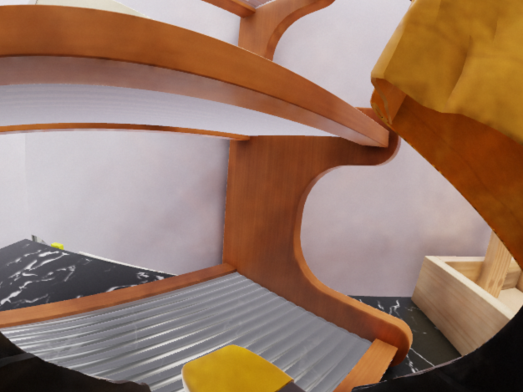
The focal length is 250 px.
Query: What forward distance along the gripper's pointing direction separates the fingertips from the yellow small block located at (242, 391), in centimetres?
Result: Only counting the approach direction, the yellow small block located at (242, 391) is forward of the fingertip plane by 0.6 cm.
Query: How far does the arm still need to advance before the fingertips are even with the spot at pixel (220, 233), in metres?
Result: The approach-axis offset between the TCP and the spot at pixel (220, 233) is 0.190 m.
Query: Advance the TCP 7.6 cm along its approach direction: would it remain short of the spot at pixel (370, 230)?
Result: yes
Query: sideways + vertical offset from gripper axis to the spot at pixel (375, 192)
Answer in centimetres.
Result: The in-plane displacement from the gripper axis to the spot at pixel (375, 192) amounts to 13.5 cm right and 8.6 cm up.
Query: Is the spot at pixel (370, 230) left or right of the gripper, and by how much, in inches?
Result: The sideways correction needed to align the end effector with the spot at pixel (370, 230) is 5.2 in right.
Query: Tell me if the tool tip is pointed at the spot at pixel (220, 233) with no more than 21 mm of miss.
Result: no
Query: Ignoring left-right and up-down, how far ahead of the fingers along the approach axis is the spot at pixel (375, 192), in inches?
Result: Only counting the approach direction, the spot at pixel (375, 192) is forward of the fingertip plane by 6.1 in.
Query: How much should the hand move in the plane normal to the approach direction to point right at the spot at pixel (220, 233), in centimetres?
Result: To line the gripper up with the spot at pixel (220, 233) in its own frame, it should move 2.6 cm left and 4.1 cm up.
